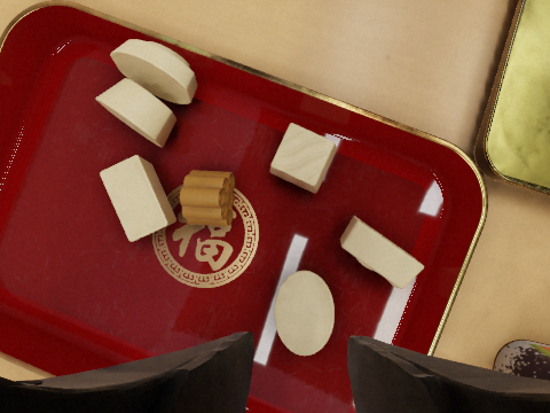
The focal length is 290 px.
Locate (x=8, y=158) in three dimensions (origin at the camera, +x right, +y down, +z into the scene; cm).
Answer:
(-14.0, -2.5, 16.8)

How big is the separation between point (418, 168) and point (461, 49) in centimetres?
6.6

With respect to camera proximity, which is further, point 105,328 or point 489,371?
point 105,328

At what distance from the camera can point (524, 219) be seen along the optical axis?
5.40 inches

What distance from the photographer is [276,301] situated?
0.14 m

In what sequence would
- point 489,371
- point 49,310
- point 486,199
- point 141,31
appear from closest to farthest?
1. point 489,371
2. point 486,199
3. point 141,31
4. point 49,310

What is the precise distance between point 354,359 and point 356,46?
0.479ft

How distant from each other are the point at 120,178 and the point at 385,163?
129mm

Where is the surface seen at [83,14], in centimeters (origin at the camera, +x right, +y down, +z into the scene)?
(-9.0, -9.1, 14.8)

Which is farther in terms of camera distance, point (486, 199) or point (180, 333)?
point (180, 333)

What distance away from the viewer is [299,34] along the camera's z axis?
0.15m

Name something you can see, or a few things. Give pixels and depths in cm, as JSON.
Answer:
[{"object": "curved white chocolate", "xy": [154, 57], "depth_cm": 13.3}, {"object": "brown chocolate", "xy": [210, 187], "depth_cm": 13.7}, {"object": "white chocolate cube", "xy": [311, 154], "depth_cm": 13.3}]

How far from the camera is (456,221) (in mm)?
132

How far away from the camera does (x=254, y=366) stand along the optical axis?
0.492ft

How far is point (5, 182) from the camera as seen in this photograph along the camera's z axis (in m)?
0.17

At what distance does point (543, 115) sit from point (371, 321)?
13.6 cm

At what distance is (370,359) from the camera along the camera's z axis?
2.73 inches

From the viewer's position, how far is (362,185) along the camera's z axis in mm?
144
